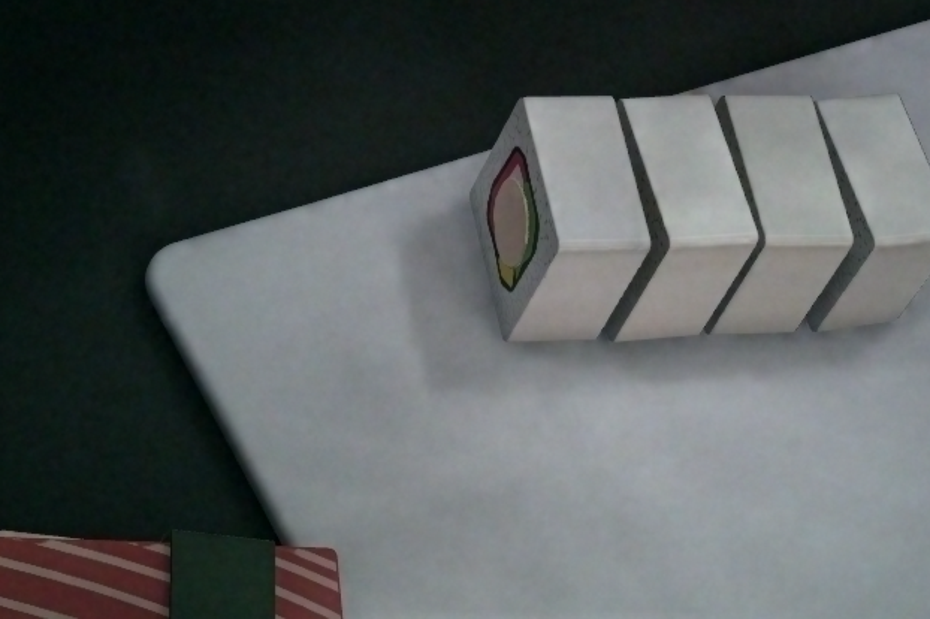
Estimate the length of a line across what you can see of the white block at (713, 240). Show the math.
Real size: about 5.1 cm
Endpoints: (712, 101), (715, 334)
Size in pixels = sqrt((715 - 712)^2 + (334 - 101)^2) = 233 px
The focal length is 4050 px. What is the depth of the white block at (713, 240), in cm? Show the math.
Depth = focal length * real size / size in pixels = 4050 * 5.1 / 233 = 88.6 cm
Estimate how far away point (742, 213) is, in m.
0.831
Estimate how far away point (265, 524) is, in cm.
80.9
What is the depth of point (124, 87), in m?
0.855
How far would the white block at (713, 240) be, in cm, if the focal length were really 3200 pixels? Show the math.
Depth = focal length * real size / size in pixels = 3200 * 5.1 / 233 = 70.0 cm
